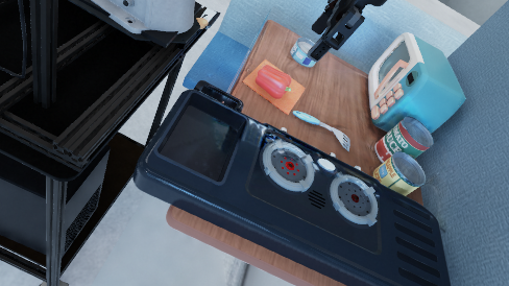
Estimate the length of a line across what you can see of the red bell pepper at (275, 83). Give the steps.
True span ≈ 6.7 cm
Edge pixels: (257, 74), (289, 90)
Span in the image = √((289 - 257)² + (90 - 74)²) = 36 px
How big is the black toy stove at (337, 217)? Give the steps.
True span ≈ 45.8 cm
Edge pixels: (158, 128), (448, 273)
Span in the image = √((448 - 158)² + (273 - 128)²) = 324 px
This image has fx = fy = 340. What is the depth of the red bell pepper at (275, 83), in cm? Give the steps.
Depth = focal length · true span / span in the image = 340 · 6.7 / 36 = 63.3 cm
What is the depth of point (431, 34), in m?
0.990
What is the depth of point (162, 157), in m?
0.418
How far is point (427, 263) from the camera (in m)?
0.488
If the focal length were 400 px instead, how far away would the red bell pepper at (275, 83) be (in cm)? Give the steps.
Depth = focal length · true span / span in the image = 400 · 6.7 / 36 = 74.4 cm
